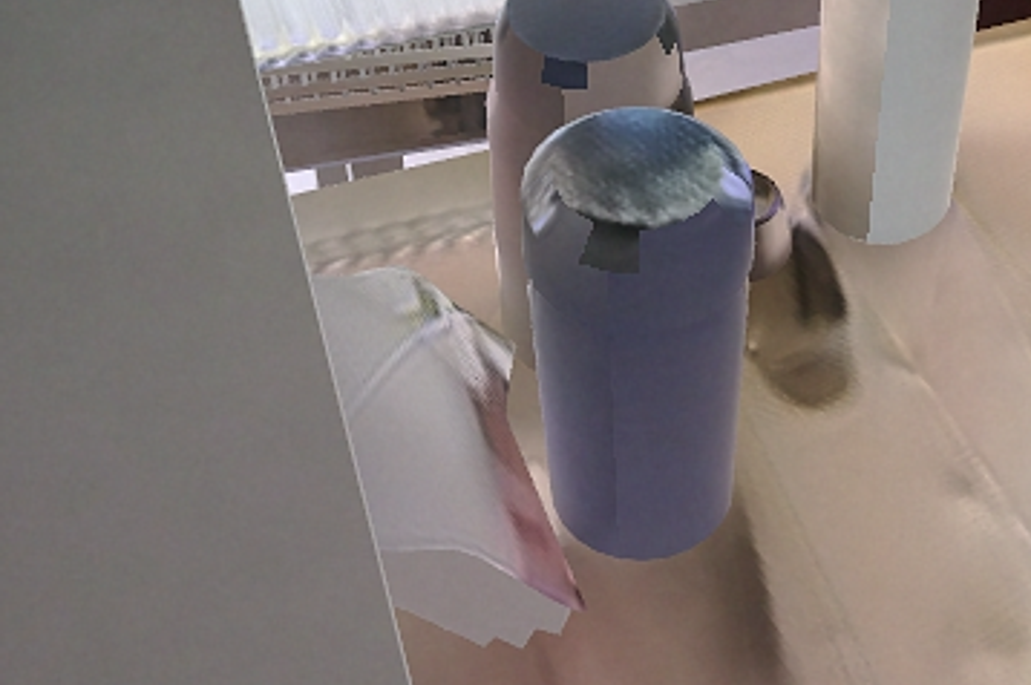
camera range to the wire tray located at (476, 70): 1121 mm
width across the purple-blue flask located at (655, 438): 79 mm
true distance the purple-blue flask located at (655, 438) to the wire tray located at (476, 70): 325 mm
